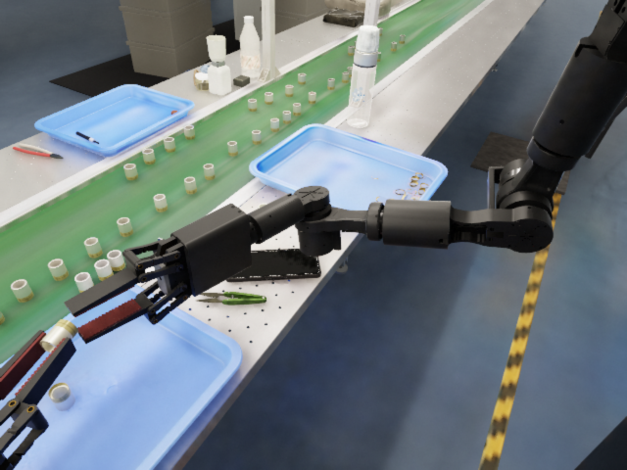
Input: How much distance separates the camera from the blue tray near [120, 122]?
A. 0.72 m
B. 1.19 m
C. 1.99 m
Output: B
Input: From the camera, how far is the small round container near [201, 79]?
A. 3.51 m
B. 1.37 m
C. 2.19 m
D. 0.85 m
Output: B
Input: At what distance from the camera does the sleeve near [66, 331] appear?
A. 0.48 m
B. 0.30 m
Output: A
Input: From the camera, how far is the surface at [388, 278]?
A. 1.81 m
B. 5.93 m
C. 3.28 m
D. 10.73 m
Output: A
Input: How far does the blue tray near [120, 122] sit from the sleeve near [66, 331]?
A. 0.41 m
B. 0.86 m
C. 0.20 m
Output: B
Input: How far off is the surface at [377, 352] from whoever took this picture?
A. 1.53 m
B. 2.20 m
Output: A
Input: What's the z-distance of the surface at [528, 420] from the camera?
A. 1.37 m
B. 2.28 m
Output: A
